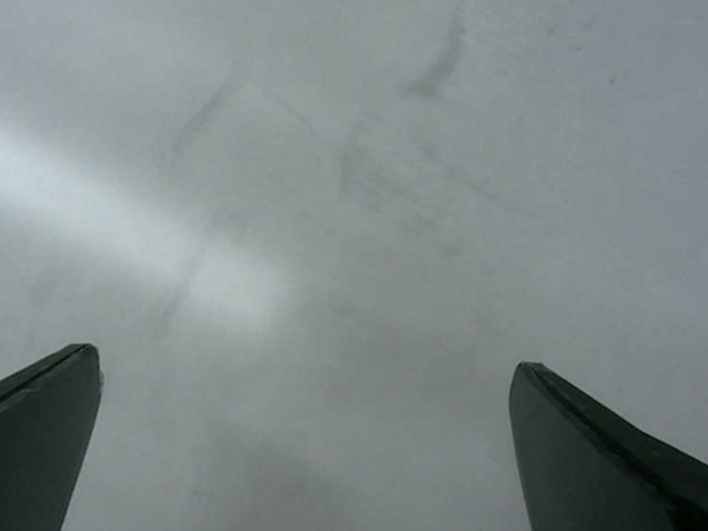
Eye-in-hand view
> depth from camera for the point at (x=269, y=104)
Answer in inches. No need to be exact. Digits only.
10
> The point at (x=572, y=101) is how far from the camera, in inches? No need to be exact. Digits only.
10
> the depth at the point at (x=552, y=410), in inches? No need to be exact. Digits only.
5
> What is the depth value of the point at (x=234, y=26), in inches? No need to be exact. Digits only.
10
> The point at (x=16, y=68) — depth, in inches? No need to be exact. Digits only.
10
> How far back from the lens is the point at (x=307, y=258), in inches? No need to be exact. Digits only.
10
